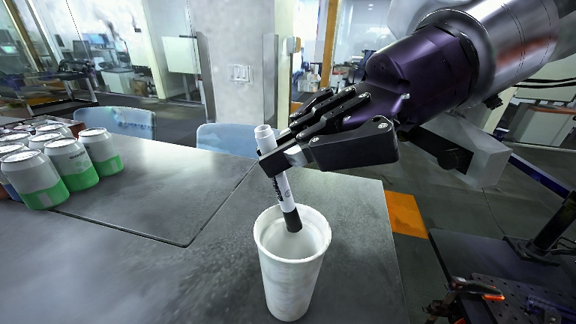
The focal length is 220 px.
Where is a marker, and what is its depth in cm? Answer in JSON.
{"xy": [286, 198], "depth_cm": 21.8}
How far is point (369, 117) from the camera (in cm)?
16.2
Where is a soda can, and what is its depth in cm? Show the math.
Location: (78, 159)
Opposite edges: (58, 138), (84, 191)
Apparent size = √((84 - 58)² + (191 - 138)²) = 59 px
Actual size ≈ 13.2 cm
Distance = focal length × actual size / apparent size = 220 × 13.2 / 59 = 49.2 cm
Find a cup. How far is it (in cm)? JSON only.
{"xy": [278, 260], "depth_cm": 21.8}
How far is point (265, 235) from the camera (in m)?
0.276
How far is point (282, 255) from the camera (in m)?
0.321
